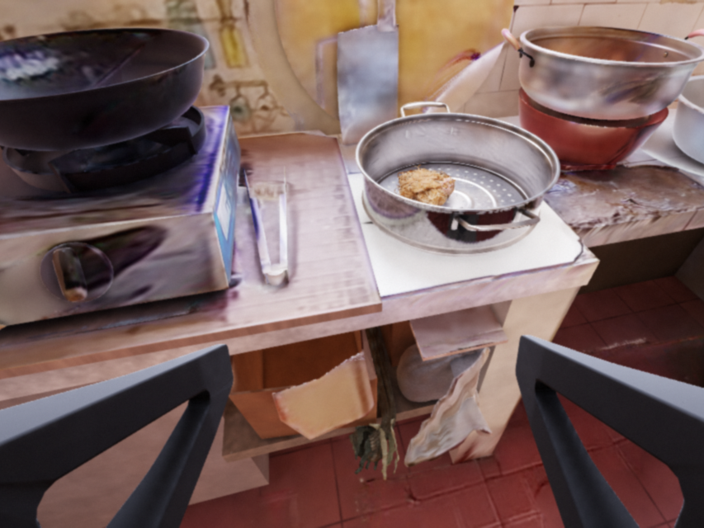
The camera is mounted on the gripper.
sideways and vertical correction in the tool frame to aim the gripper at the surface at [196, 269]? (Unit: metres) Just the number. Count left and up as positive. [0.20, -0.08]
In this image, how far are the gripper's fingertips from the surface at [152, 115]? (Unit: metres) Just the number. 0.43
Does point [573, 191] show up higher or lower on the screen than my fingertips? higher
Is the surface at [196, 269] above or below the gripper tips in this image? above
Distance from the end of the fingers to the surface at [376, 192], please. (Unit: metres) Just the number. 0.42
